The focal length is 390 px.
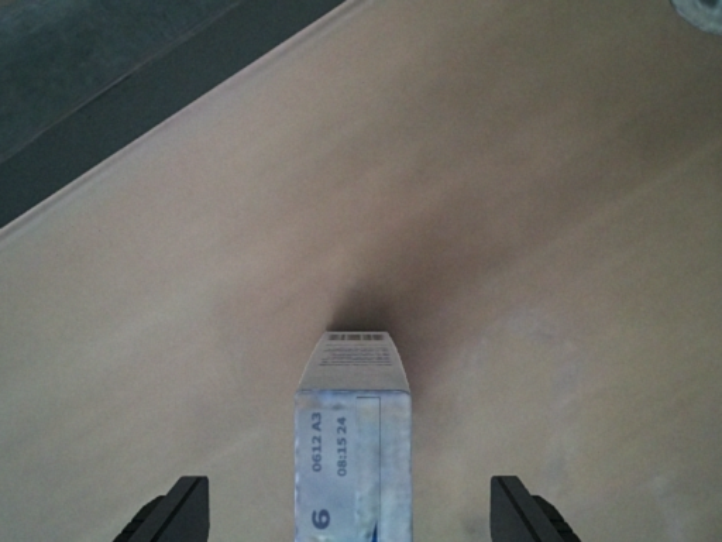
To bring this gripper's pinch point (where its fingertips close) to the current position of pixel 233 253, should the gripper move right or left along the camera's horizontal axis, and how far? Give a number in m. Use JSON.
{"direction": "left", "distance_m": 0.071}

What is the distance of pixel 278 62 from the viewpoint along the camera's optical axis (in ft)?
0.731

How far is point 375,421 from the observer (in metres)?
0.127

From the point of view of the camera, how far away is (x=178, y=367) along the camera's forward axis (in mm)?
230

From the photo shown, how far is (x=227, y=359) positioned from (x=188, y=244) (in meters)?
0.071

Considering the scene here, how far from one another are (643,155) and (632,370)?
125mm

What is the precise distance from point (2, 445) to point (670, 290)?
1.327ft

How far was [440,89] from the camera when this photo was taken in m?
0.223

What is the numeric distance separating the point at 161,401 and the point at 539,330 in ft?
0.743

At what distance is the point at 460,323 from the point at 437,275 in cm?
3.1

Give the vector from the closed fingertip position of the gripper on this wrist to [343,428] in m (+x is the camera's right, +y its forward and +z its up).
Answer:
(-0.002, 0.005, 0.019)

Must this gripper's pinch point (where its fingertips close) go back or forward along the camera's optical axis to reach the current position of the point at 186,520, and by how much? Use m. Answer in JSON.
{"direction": "back", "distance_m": 0.021}

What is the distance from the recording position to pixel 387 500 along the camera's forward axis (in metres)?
0.129

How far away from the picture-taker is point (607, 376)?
0.754 feet

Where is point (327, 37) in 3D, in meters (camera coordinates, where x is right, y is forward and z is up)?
(-0.019, 0.222, 0.133)

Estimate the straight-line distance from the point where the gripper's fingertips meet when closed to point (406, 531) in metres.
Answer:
0.025

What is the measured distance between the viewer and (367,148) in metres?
0.225

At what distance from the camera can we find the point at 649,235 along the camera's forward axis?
0.743 feet

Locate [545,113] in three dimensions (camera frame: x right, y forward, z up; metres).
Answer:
(0.106, 0.224, 0.090)

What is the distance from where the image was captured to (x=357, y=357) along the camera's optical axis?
0.167 metres

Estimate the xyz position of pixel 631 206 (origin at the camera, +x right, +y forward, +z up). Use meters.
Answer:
(0.156, 0.226, 0.037)

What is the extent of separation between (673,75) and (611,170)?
6.3cm
